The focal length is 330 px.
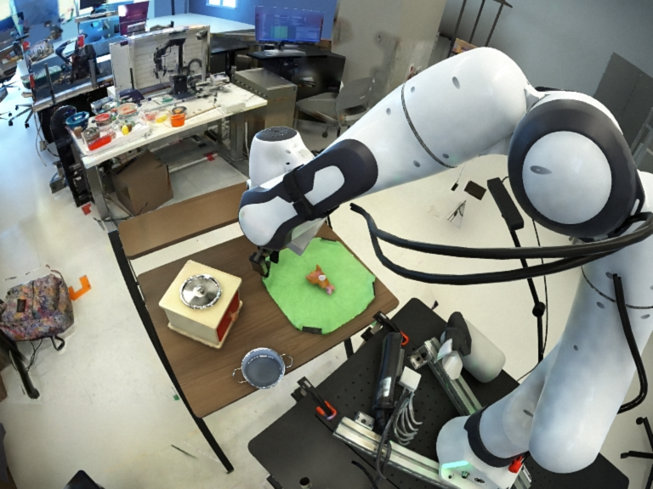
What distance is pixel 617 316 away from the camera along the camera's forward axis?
0.221 m

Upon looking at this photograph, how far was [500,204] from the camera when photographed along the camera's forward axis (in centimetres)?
72.2

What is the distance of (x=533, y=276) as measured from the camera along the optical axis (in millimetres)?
118

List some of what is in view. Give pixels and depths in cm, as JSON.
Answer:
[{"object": "white charger", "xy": [411, 378], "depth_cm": 69.2}, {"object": "silver pot", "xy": [253, 364], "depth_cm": 72.2}, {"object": "orange plush toy", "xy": [315, 277], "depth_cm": 90.2}, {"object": "wooden box", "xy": [214, 318], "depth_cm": 67.0}, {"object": "pot lid", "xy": [195, 289], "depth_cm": 70.5}]

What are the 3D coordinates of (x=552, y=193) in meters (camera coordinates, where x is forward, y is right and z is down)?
(0.186, 0.154, -0.035)

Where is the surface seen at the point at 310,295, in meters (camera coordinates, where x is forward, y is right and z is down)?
(0.889, -0.043, 0.138)

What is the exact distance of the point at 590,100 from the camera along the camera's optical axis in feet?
0.614

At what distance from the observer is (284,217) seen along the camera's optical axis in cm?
41.9

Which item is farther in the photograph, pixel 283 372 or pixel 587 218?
pixel 283 372

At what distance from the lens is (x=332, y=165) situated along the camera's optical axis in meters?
0.343

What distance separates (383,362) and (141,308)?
67.4 centimetres

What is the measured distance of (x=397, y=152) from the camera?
0.319 m

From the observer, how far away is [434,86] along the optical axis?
27.0 cm

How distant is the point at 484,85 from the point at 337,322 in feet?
2.302

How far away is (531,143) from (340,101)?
2.129 metres

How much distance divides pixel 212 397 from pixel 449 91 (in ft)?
2.349

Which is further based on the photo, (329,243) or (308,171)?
(329,243)

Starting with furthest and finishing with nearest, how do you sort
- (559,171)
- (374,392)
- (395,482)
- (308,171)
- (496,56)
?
(374,392)
(395,482)
(308,171)
(496,56)
(559,171)
